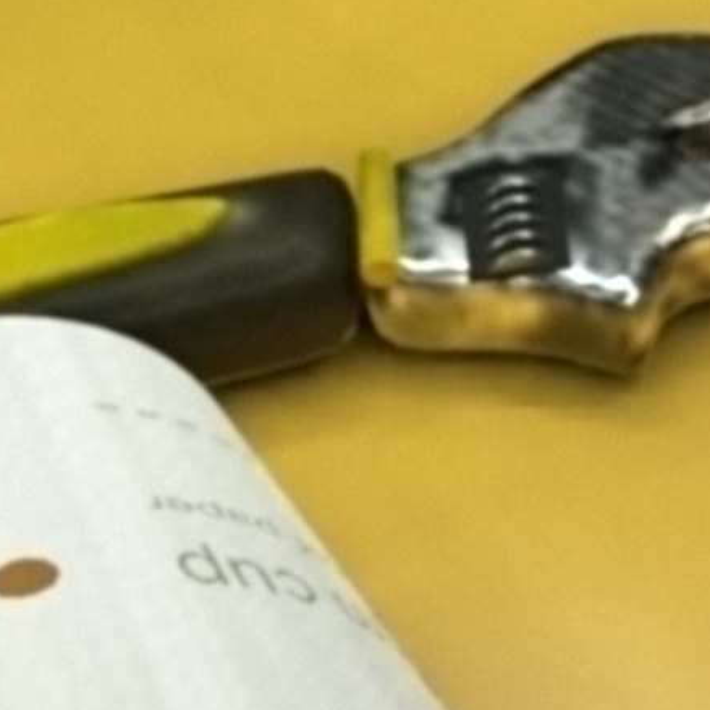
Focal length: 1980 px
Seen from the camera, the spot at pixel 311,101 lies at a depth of 0.297 meters.
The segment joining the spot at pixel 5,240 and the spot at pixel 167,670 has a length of 0.118 meters.
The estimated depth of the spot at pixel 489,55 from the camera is 0.301 meters.
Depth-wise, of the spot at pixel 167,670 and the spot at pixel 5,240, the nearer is the spot at pixel 167,670.
